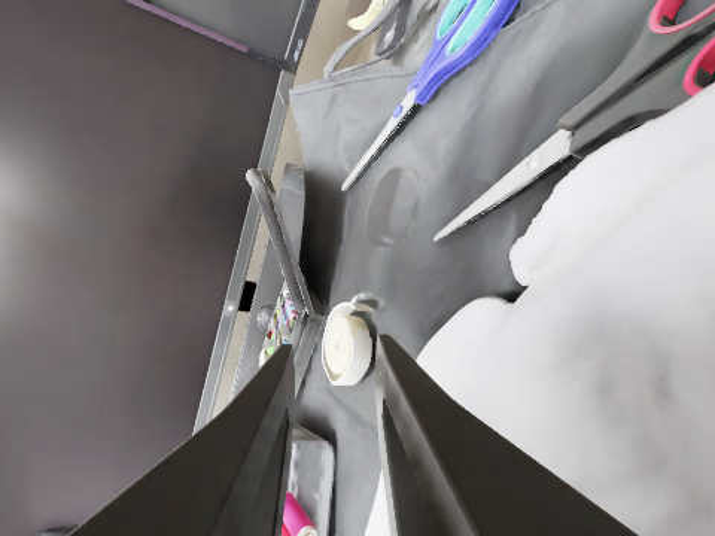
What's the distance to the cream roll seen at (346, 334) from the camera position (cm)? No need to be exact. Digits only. 29
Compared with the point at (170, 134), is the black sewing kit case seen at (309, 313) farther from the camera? no
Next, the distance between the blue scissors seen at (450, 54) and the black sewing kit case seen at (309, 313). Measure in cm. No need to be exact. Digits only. 24
